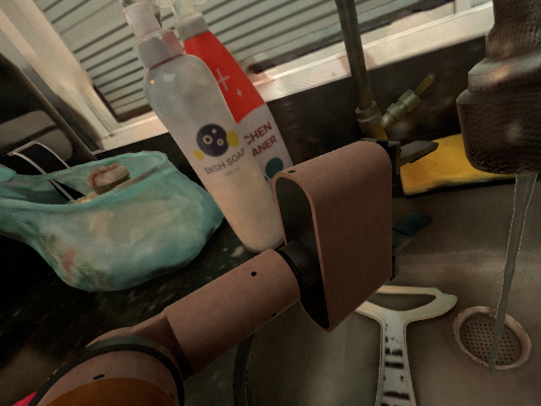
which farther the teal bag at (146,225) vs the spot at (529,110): The teal bag at (146,225)
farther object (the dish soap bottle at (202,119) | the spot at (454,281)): The spot at (454,281)
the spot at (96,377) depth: 10.0 centimeters
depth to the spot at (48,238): 32.5 centimeters
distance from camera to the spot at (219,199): 28.8 centimeters
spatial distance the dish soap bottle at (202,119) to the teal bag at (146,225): 17.3 centimeters
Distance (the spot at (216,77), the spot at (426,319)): 39.6 centimeters
